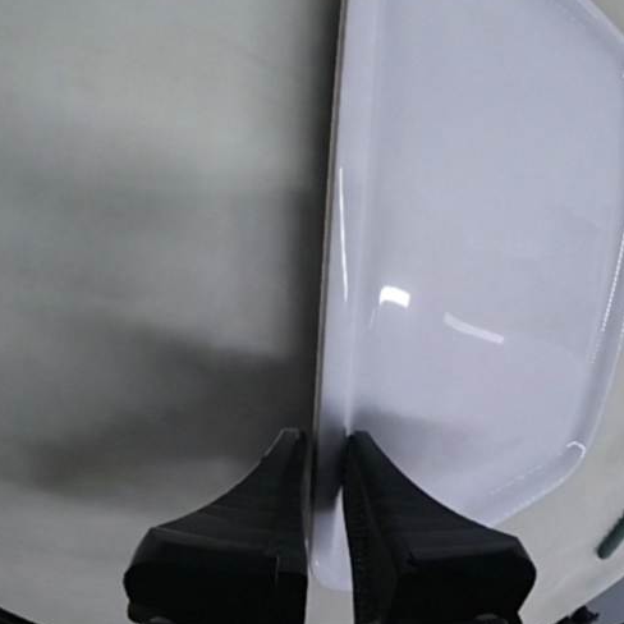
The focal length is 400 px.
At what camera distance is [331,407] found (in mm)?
101

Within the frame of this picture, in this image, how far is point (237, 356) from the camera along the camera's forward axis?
12.1 centimetres

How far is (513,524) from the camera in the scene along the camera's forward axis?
0.215 metres

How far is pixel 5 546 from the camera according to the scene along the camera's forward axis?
0.348 ft

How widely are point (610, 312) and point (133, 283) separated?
231mm

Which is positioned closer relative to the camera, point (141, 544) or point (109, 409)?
point (141, 544)

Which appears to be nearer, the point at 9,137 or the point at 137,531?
the point at 9,137

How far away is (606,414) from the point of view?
223mm

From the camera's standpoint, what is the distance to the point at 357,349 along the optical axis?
0.110 metres

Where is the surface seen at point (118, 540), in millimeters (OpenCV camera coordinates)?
(-76, 86, 123)

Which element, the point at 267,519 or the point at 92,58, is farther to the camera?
the point at 92,58

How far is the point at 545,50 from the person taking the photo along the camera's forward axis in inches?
4.57

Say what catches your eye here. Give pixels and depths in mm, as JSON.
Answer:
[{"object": "green scarf", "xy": [608, 550], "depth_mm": 309}]

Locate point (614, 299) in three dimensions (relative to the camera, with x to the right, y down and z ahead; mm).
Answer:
(169, -9, 178)

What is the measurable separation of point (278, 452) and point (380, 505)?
34 millimetres

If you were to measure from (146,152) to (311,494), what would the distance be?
0.109 metres

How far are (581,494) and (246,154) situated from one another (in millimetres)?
336

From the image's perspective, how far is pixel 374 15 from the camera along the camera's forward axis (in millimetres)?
80
